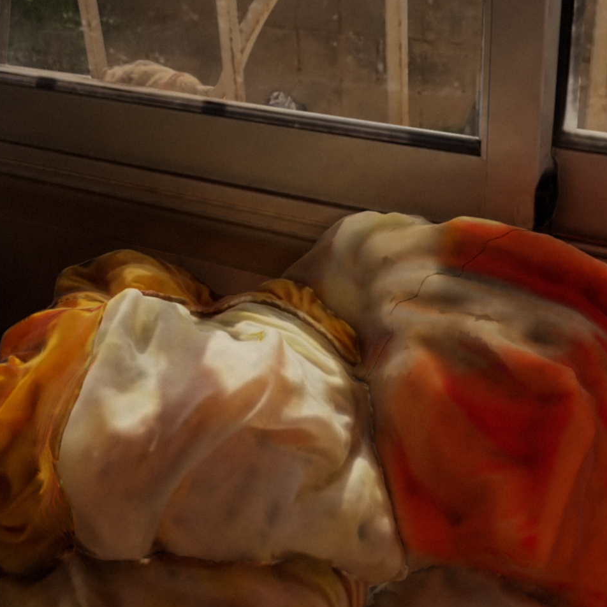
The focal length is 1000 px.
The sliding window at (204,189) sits 66.7cm from the camera.
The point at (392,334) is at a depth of 49.8cm.
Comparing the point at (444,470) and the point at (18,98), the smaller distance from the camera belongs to the point at (444,470).
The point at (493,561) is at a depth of 43.8cm.
